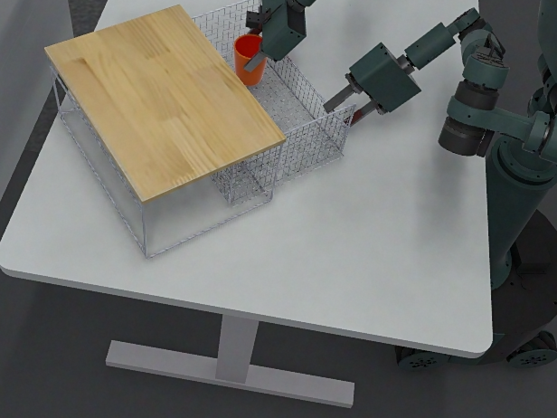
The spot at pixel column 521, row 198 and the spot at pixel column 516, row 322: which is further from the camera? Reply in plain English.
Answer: The spot at pixel column 516, row 322 is deeper.
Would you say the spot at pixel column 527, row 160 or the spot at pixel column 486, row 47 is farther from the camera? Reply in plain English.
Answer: The spot at pixel column 527, row 160 is further.
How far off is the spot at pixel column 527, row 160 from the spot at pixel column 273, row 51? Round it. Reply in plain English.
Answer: It's about 2 feet.
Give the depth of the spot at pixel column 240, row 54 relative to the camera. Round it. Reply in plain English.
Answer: Around 4 feet.
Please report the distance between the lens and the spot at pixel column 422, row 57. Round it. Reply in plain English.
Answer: That's 4 feet.
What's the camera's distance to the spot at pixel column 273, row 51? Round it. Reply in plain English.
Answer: 4 feet or so.
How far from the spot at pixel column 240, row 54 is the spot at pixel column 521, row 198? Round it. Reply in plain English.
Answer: 2 feet
